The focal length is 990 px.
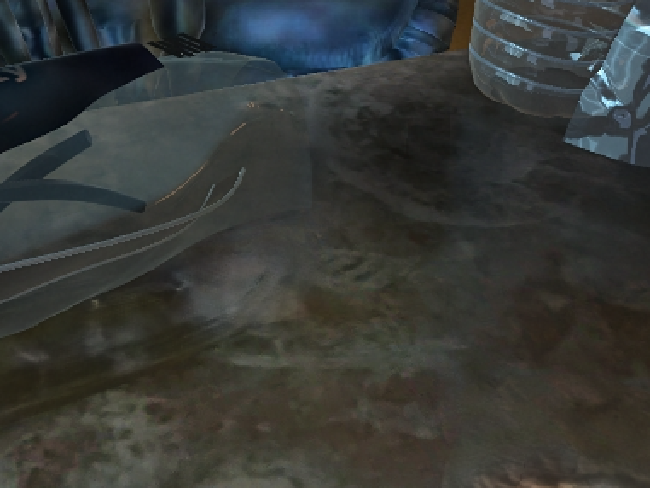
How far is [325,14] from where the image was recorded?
678 mm

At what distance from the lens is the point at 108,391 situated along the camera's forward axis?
24.0cm

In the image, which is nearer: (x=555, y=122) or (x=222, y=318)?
(x=222, y=318)

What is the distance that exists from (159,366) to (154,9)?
0.431 m

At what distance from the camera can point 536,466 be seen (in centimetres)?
22.6

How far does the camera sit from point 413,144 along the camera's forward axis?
353 mm

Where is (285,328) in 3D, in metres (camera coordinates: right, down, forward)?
(-0.010, 0.023, 0.264)

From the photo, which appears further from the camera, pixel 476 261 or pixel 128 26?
pixel 128 26

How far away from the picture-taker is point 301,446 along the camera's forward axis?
22.8cm

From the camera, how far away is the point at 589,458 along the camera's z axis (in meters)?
0.229

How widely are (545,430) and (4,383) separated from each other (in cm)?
13.2

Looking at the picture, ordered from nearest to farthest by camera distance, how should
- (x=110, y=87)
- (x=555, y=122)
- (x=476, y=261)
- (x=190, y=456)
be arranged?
(x=190, y=456), (x=110, y=87), (x=476, y=261), (x=555, y=122)

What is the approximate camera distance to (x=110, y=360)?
249 millimetres

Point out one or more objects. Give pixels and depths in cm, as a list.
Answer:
- plastic package (149, 166): 24.5 cm

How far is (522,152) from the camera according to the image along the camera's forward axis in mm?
351

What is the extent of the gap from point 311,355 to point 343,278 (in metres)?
0.036

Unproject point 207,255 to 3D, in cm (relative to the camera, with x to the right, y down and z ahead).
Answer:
(-3.5, 0.3, 29.0)

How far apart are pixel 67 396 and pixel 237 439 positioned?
0.145 feet
